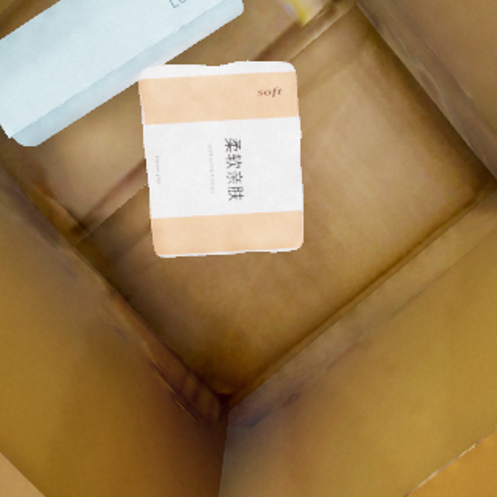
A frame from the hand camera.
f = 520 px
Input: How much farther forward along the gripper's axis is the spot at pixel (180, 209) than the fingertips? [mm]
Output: 181
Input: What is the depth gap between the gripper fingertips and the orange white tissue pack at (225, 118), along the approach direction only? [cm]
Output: 20.4
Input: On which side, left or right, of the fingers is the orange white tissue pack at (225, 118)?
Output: left
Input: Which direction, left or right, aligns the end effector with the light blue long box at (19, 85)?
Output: left
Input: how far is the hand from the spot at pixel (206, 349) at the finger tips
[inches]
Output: 9.9
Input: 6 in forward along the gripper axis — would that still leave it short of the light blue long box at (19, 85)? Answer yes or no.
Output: Yes.
